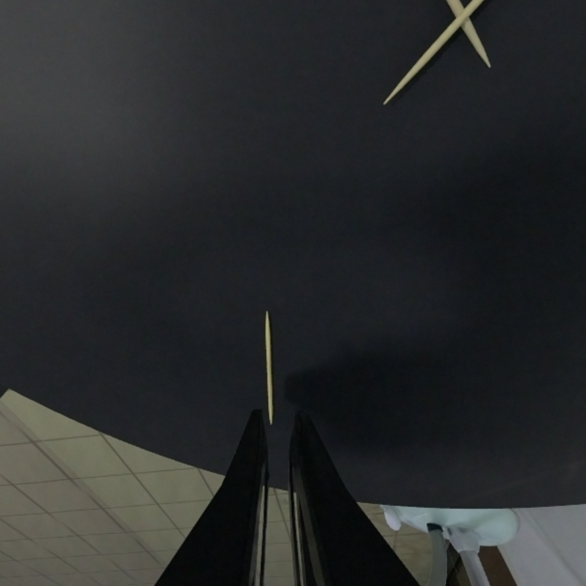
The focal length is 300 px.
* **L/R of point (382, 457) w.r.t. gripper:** right
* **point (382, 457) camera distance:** 15 cm
